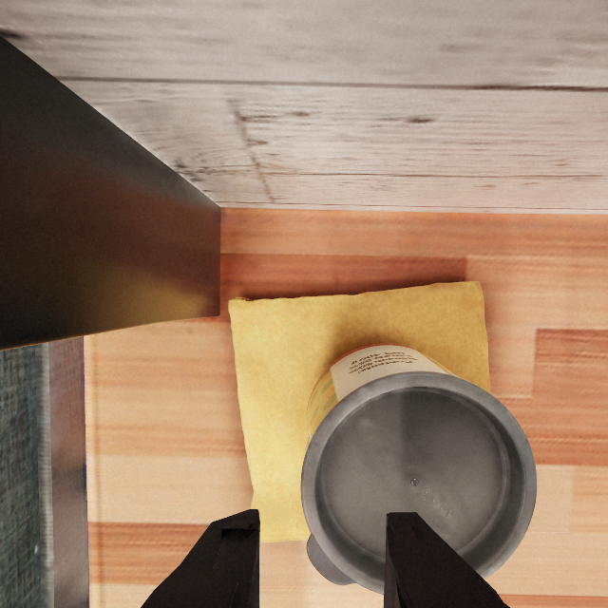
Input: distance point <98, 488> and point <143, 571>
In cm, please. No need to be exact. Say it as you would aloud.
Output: Four centimetres.
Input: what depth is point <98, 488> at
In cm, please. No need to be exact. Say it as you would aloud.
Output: Nineteen centimetres.
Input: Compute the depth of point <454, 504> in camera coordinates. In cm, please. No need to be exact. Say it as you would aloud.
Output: Thirteen centimetres.
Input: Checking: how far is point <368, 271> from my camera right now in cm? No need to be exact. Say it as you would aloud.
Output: Eighteen centimetres.
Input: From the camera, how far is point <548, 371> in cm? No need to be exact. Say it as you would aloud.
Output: Eighteen centimetres.
